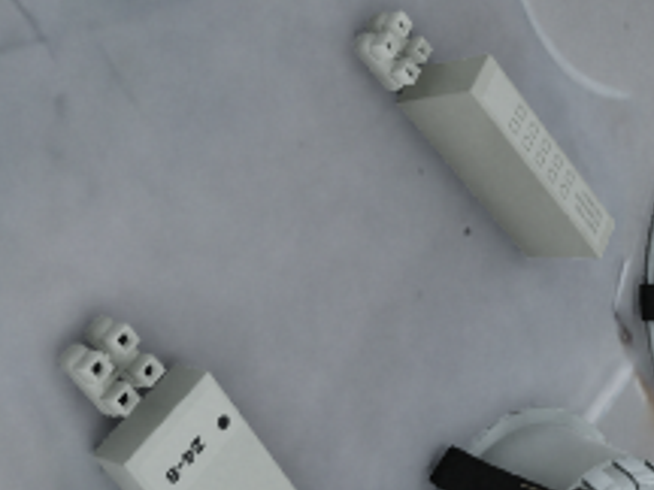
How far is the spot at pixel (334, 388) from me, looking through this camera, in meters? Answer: 0.325 meters.
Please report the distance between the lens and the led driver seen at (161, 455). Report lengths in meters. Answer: 0.258 meters.
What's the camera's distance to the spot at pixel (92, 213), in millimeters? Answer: 264 millimeters.
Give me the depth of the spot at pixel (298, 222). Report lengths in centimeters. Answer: 31.4 centimeters.
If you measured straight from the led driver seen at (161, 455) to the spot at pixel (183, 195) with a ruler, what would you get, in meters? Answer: 0.076 meters.
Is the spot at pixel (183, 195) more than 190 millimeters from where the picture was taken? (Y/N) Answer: Y.
